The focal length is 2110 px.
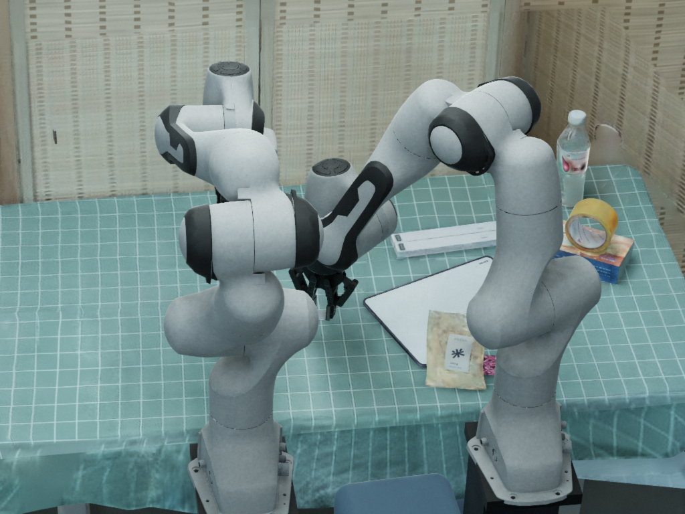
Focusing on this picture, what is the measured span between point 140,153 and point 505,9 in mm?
796

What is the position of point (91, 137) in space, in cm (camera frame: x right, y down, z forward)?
(-50.7, -24.2, 426.9)

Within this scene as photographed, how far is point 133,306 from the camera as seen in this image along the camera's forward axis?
4.08m

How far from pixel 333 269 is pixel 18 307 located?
0.69 meters

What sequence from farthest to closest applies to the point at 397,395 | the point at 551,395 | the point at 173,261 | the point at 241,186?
the point at 173,261, the point at 397,395, the point at 551,395, the point at 241,186

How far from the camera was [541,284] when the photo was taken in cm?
353.6

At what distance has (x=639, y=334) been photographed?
406.4cm

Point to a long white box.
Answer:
(472, 235)

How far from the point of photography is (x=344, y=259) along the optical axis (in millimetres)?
3700

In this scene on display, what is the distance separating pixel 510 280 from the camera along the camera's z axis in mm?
3495

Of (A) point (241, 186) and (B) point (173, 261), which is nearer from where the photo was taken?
(A) point (241, 186)

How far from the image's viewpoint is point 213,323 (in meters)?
3.38

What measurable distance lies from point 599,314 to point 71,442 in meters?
1.06

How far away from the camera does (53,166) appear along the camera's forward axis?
4301 millimetres

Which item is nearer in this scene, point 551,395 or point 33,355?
point 551,395

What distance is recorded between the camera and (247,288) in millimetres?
3220

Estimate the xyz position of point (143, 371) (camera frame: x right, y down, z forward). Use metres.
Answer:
(-0.371, 0.213, 3.935)

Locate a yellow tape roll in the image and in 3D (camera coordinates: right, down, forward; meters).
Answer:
(593, 210), at (0.491, -0.091, 4.135)

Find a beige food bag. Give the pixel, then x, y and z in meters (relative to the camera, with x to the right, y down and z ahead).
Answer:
[446,368], at (0.193, 0.206, 3.908)

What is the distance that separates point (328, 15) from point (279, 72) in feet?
0.53
